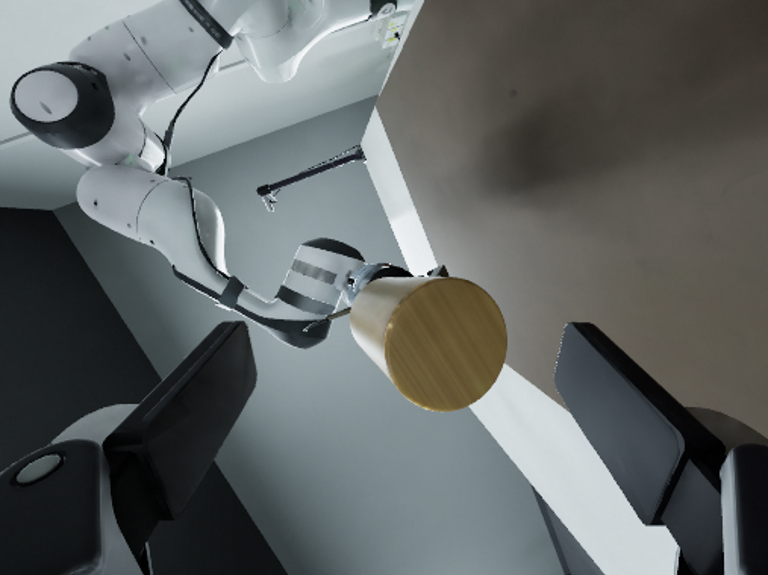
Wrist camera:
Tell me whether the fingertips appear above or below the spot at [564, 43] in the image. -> below
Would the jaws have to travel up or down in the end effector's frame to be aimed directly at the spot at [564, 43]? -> up
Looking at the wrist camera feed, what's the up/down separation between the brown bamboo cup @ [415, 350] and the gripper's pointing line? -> 2.2 inches down
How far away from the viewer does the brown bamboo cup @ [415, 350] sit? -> 7.0 inches
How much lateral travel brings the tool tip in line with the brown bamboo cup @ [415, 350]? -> 0.3 inches to the right
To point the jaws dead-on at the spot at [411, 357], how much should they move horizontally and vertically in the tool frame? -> 0.2 inches to the right, 2.3 inches down
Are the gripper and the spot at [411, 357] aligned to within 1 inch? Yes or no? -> no
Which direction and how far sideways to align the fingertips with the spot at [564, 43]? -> 6.6 inches to the right
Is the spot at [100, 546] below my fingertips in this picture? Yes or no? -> yes
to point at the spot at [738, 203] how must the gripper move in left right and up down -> 10.4 inches to the right, 0.4 inches up
